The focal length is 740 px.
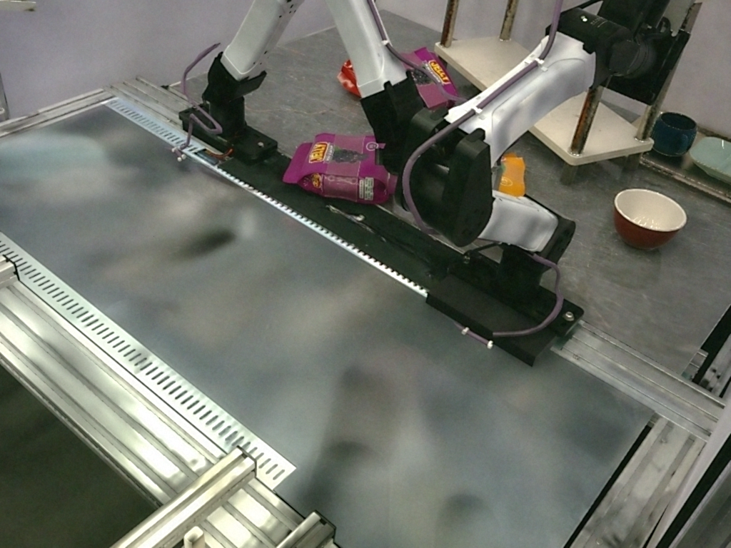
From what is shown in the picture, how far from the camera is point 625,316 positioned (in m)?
1.106

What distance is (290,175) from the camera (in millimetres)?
1253

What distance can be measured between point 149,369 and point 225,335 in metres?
0.110

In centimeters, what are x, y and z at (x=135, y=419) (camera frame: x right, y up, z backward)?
(-27.1, -17.2, -87.0)

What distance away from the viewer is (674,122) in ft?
4.963

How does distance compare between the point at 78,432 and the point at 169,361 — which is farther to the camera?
the point at 169,361

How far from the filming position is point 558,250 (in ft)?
3.299

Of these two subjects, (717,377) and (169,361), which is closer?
(169,361)

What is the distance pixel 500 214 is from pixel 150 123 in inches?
31.55

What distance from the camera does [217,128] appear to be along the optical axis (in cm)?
119.2

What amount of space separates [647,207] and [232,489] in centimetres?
85.9

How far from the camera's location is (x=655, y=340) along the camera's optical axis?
3.515ft

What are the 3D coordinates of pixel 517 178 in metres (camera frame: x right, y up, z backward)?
(0.258, 0.162, -1.262)

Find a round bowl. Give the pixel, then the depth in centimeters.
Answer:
(652, 221), 127.3 centimeters

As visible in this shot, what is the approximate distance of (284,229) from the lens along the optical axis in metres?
1.176

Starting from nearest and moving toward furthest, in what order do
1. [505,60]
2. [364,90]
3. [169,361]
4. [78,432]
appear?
[78,432] < [169,361] < [364,90] < [505,60]

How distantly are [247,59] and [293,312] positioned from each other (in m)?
0.439

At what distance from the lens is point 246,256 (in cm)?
111.5
